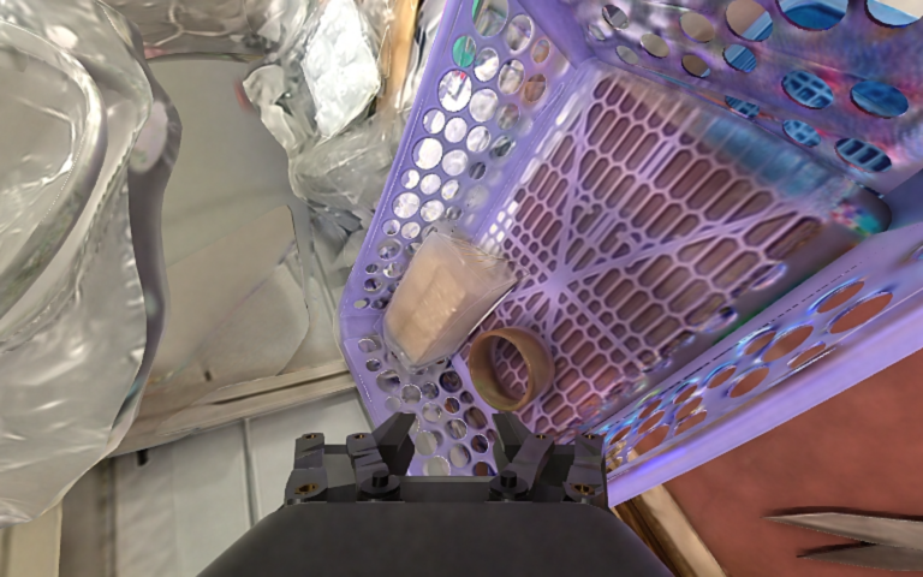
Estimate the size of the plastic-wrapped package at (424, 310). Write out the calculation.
Physical size ≈ 18.1 cm
Edges: (389, 347), (482, 250)
Size in pixels = √((482 - 389)² + (347 - 250)²) = 134 px
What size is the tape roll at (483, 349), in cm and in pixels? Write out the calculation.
Physical size ≈ 9.5 cm
Edges: (473, 384), (549, 346)
Size in pixels = √((549 - 473)² + (384 - 346)²) = 85 px
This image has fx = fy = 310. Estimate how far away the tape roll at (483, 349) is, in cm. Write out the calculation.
Depth = focal length × physical size / size in pixels = 310 × 9.5 / 85 = 34.6 cm
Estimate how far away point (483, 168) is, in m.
0.364
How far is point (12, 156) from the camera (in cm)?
19.4
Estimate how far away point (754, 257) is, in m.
0.221
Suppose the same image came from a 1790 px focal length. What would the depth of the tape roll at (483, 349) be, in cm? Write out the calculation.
Depth = focal length × physical size / size in pixels = 1790 × 9.5 / 85 = 200.1 cm
